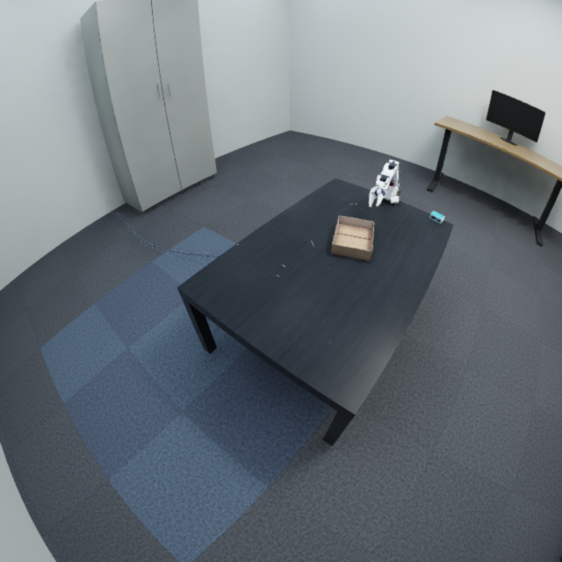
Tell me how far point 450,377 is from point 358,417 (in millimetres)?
528

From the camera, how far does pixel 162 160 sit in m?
2.159

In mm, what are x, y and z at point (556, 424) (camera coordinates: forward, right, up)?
(868, 1499, -782)

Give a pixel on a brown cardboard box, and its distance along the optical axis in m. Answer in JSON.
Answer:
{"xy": [347, 234], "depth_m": 1.232}

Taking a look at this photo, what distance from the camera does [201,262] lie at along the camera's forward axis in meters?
1.810

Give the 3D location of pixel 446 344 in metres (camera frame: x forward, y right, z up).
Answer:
(1.317, 0.889, -0.342)

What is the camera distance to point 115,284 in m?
1.685

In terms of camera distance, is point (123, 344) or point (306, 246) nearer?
point (306, 246)

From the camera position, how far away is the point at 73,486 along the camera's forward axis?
2.593 feet

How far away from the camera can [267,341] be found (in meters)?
0.866

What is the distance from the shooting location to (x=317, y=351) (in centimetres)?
83.5

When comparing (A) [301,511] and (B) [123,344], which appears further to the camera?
(B) [123,344]

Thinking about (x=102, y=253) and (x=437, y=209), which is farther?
(x=437, y=209)

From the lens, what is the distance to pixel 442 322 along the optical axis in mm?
1420

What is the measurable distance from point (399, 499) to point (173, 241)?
2.084m

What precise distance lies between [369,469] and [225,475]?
1.891 feet

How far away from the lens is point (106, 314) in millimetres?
1506

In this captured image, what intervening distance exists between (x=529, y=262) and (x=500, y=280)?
579mm
